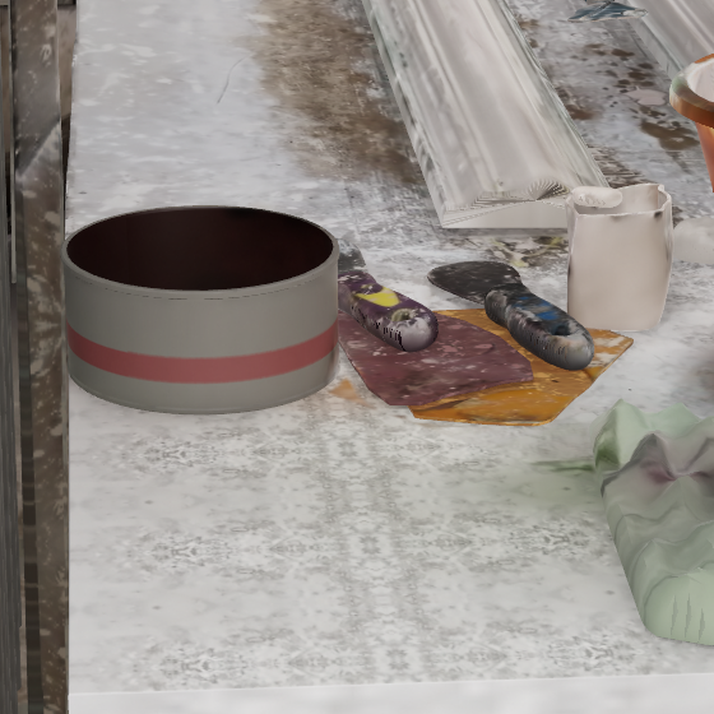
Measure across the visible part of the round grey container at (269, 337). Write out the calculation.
Real size ≈ 16.4 cm
Edge pixels: (66, 311), (337, 308)
Apparent size = √((337 − 66)² + (311 − 308)²) = 271 px
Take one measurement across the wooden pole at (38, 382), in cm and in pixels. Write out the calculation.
Real size ≈ 3.9 cm
Edge pixels: (19, 383), (66, 381)
Apparent size = √((66 − 19)² + (383 − 381)²) = 47 px
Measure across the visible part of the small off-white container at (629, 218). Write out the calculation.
Real size ≈ 6.8 cm
Edge pixels: (567, 259), (672, 256)
Apparent size = √((672 − 567)² + (259 − 256)²) = 105 px
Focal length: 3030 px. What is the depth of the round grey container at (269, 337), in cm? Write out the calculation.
Depth = focal length × real size ÷ apparent size = 3030 × 16.4 ÷ 271 = 183.4 cm
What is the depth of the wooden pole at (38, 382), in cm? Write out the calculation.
Depth = focal length × real size ÷ apparent size = 3030 × 3.9 ÷ 47 = 251.4 cm
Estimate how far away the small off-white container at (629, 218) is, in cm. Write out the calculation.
Depth = focal length × real size ÷ apparent size = 3030 × 6.8 ÷ 105 = 196.2 cm
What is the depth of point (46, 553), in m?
2.601
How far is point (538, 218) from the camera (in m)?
2.109
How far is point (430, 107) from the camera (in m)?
2.352
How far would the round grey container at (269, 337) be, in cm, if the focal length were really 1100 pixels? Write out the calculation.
Depth = focal length × real size ÷ apparent size = 1100 × 16.4 ÷ 271 = 66.6 cm
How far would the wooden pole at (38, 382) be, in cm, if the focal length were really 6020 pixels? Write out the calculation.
Depth = focal length × real size ÷ apparent size = 6020 × 3.9 ÷ 47 = 499.5 cm
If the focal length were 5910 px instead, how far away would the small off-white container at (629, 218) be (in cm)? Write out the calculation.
Depth = focal length × real size ÷ apparent size = 5910 × 6.8 ÷ 105 = 382.7 cm
